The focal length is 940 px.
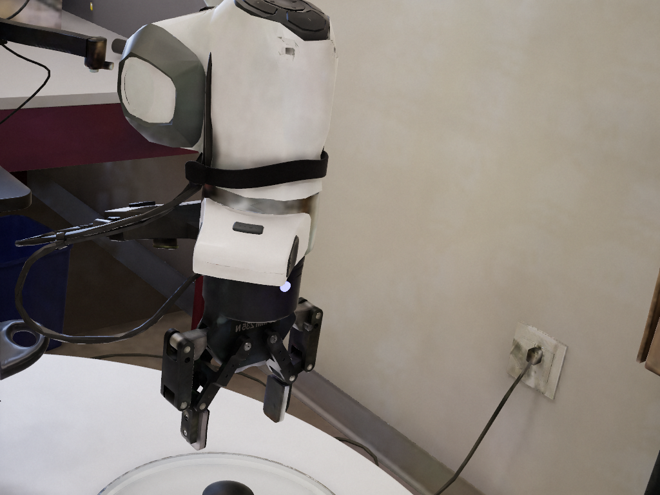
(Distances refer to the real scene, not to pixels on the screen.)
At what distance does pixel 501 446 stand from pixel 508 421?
0.210 feet

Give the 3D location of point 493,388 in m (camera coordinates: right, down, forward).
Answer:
(0.338, 0.291, 1.945)

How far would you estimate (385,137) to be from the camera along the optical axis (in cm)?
207.7

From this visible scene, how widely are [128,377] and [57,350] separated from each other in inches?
60.88

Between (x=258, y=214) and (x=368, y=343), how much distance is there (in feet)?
5.232

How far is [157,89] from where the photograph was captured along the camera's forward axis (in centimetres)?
66.8

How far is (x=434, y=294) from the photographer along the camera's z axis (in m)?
2.035

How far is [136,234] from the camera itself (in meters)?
0.711

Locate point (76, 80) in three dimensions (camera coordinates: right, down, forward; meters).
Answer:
(-0.609, -0.402, 2.260)

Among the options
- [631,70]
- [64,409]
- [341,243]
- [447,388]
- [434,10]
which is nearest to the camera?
[64,409]

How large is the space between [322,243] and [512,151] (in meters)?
0.632

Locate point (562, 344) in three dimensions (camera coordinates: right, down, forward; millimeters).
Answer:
(442, 184, 1787)

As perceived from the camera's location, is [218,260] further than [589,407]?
No

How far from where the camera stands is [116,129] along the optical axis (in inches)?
88.41

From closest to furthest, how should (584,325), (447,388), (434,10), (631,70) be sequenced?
(631,70) → (584,325) → (434,10) → (447,388)

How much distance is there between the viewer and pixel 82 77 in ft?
7.535

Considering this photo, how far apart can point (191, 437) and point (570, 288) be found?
1173 mm

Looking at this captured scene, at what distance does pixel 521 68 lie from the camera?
177.3 centimetres

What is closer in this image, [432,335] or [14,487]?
[14,487]

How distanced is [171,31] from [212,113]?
2.99 inches

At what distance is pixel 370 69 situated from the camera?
208.3cm

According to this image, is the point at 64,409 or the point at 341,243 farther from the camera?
the point at 341,243

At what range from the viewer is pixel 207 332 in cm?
70.4
